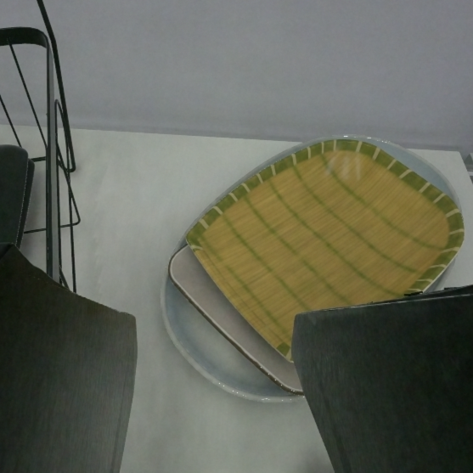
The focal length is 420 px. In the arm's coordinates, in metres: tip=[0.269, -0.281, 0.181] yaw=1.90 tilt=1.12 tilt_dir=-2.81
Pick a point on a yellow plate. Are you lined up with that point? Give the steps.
Yellow plate: pixel (362, 249)
Where the gripper would land if lowered straight down: (201, 469)
Gap right in the picture ≈ 0.147 m
Gap up in the picture ≈ 0.167 m
Picture right, in the arm's axes = (cos(yaw), sin(yaw)) = (cos(1.90), sin(1.90)) = (-0.323, 0.946)
Picture up, in the arm's axes = (-sin(yaw), cos(yaw)) = (-0.946, -0.323)
Move = gap right × picture right + gap up × picture up = 0.147 × (-0.323, 0.946) + 0.167 × (-0.946, -0.323) = (-0.205, 0.085) m
Target = tip + move = (0.269, -0.281) + (-0.205, 0.085) = (0.064, -0.196) m
Length of the move = √((-0.205)² + 0.085²) = 0.222 m
Lined up (within 0.02 m)? 0.222 ≥ 0.02, so no
